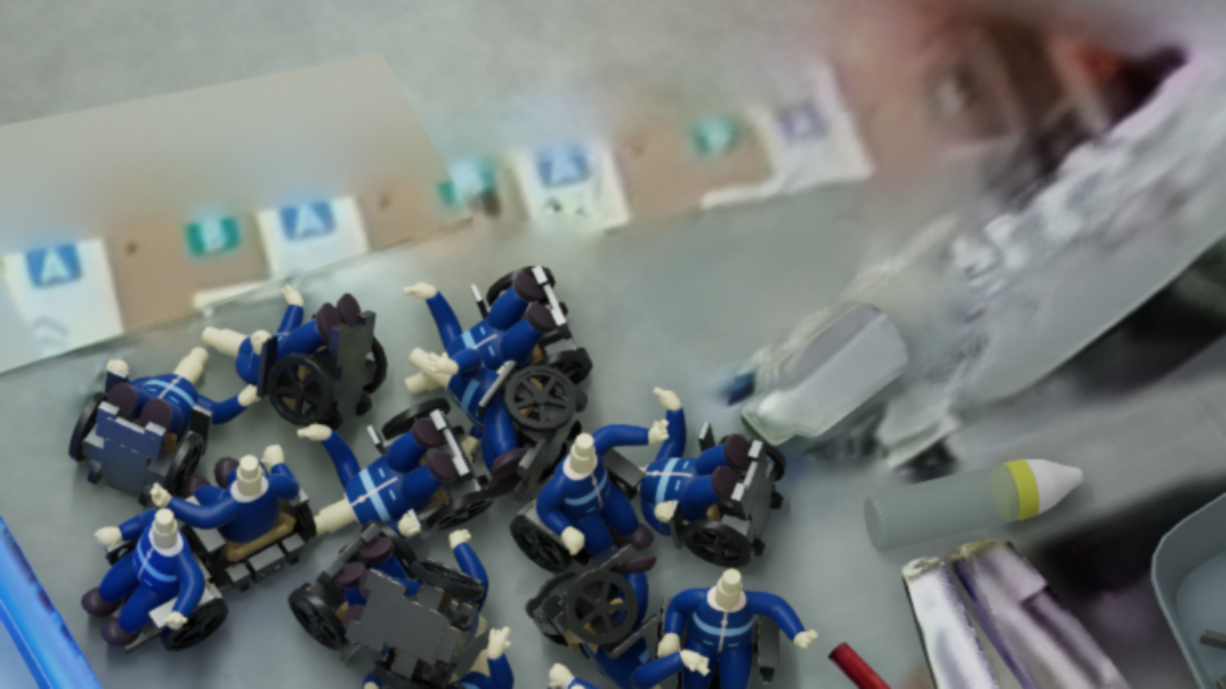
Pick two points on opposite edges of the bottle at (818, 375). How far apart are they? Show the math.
Physical size ≈ 3.0 cm
Edge pixels: (797, 347), (847, 414)
Size in pixels = √((847 − 797)² + (414 − 347)²) = 84 px
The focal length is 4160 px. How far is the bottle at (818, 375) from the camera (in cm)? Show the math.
Distance from the camera = focal length × physical size ÷ size in pixels = 4160 × 3.0 ÷ 84 = 148.6 cm
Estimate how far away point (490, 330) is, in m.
1.48
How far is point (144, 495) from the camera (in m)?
1.45
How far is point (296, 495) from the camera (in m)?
1.42
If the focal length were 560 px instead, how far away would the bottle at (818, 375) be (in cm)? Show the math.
Distance from the camera = focal length × physical size ÷ size in pixels = 560 × 3.0 ÷ 84 = 20.0 cm
